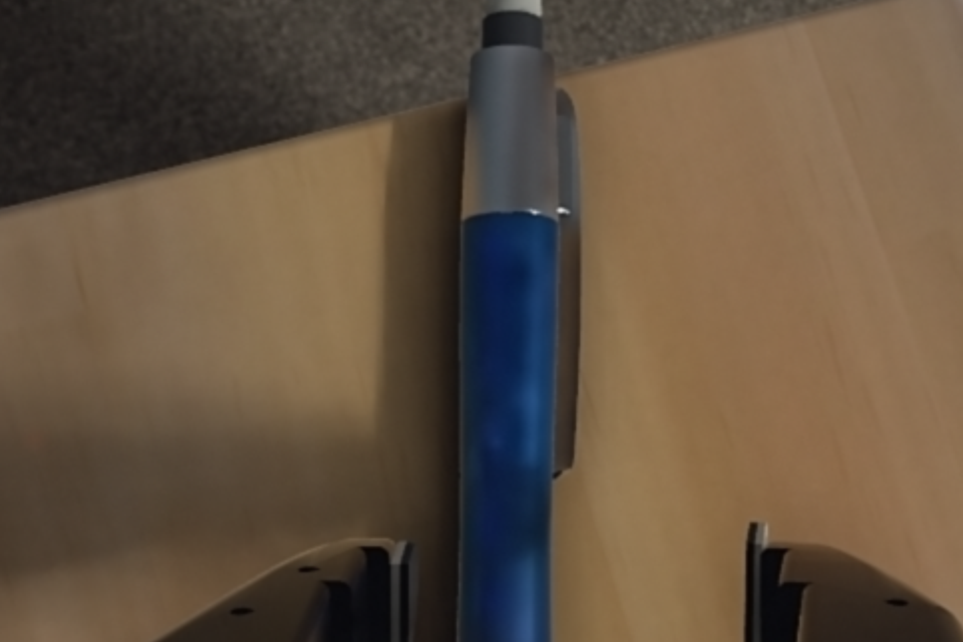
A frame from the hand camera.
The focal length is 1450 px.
Operator: What translation of the gripper, in its own frame, lands the fingertips on the blue writing utensil?
Robot: The fingertips need to go 2 mm left, 15 mm up and 18 mm forward.
Operator: With depth held fixed, what translation aligns the gripper with the point at [571, 76]?
Robot: Jog 3 mm right and 42 mm up.
Operator: Depth reading at the point at [637, 441]?
Robot: Depth: 162 mm.
Operator: What is the distance that the fingertips are from the point at [325, 489]?
Robot: About 29 mm.
Operator: How far forward along the tool axis does the point at [571, 76] sit relative to the gripper's fingertips?
Robot: The point at [571, 76]: 43 mm.
Operator: how to center the jaws on the point at [637, 441]? left or right, up or down, how much
Robot: Adjust 10 mm right and 2 mm up.
